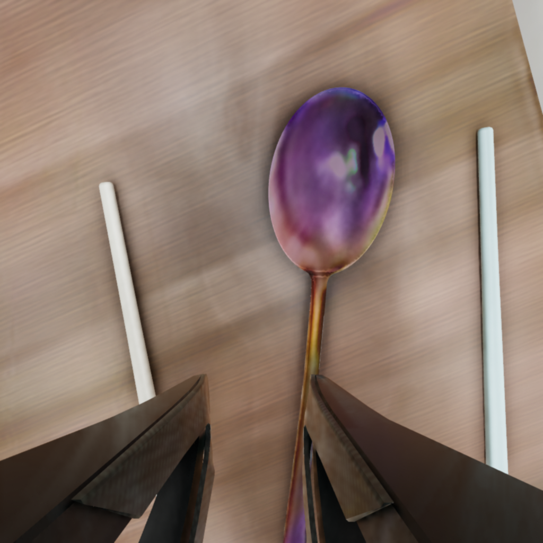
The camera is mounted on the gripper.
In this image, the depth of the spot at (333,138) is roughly 4.9 inches.
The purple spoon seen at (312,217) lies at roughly 5.4 inches from the camera.
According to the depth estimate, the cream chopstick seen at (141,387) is 5.7 inches from the camera.
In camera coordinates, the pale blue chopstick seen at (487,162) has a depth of 5.2 inches.
